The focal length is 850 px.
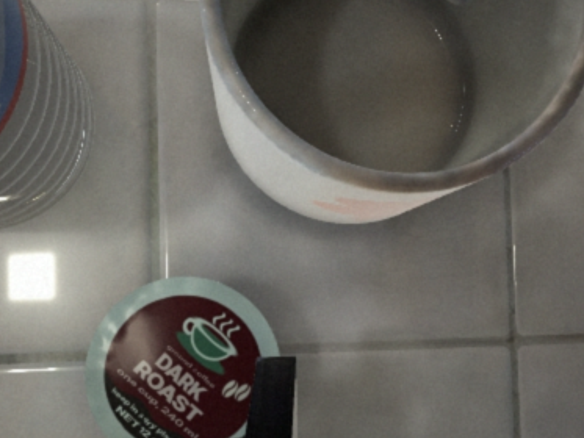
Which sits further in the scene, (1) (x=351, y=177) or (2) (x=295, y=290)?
(2) (x=295, y=290)

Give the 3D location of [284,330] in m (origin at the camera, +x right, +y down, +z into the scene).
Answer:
(-0.002, 0.035, 0.263)

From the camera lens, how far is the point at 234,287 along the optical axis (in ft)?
0.862

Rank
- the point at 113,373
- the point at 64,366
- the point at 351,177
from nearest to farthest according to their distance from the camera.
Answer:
1. the point at 351,177
2. the point at 113,373
3. the point at 64,366

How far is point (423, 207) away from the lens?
10.54 inches

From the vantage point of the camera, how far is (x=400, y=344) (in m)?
0.265

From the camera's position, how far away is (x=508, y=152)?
6.58 inches

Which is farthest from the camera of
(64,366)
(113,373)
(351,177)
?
(64,366)

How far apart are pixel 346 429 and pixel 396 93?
106 millimetres

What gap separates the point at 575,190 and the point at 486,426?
0.081m

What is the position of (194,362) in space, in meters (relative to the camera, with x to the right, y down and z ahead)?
(-0.025, 0.036, 0.216)

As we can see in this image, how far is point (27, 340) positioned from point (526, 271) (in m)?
0.156

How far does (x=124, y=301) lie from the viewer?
0.217 metres

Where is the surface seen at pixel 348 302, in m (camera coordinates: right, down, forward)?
(0.018, 0.026, 0.264)

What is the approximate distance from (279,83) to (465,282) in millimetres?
86

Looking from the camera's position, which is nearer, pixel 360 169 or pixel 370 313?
pixel 360 169

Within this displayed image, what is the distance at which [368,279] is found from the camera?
0.265 metres

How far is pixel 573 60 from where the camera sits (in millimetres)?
172

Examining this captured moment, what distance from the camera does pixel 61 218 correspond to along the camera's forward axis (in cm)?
26.1

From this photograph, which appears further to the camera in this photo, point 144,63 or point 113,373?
point 144,63

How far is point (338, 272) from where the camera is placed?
0.265 metres

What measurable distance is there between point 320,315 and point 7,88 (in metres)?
0.134
